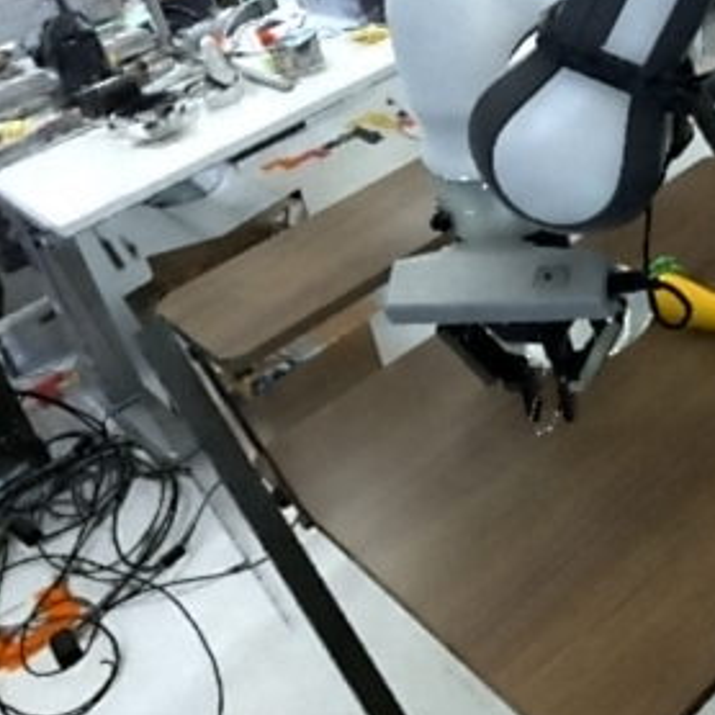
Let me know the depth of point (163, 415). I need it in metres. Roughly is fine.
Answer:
Around 2.2 m.
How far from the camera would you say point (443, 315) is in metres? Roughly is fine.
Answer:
It's roughly 0.6 m from the lens.
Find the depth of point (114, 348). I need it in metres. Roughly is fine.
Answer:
Roughly 2.2 m from the viewpoint.
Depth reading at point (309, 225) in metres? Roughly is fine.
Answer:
About 1.0 m.
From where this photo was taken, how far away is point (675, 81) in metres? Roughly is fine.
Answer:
Its depth is about 0.4 m.
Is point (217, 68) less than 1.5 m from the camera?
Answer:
no
